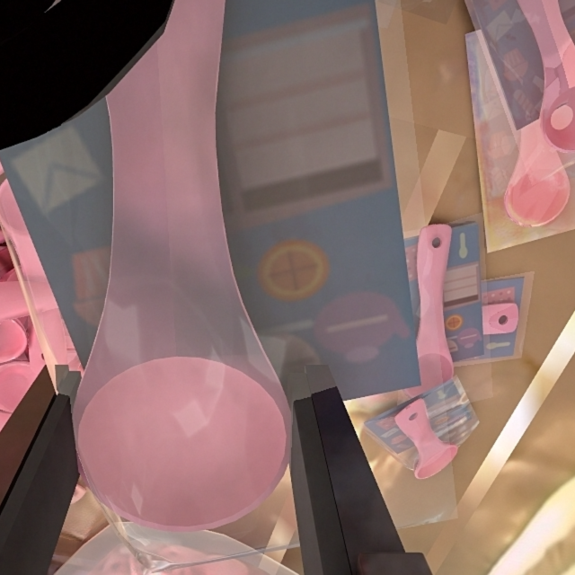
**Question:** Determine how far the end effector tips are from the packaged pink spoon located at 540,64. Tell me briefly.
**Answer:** approx 29 cm

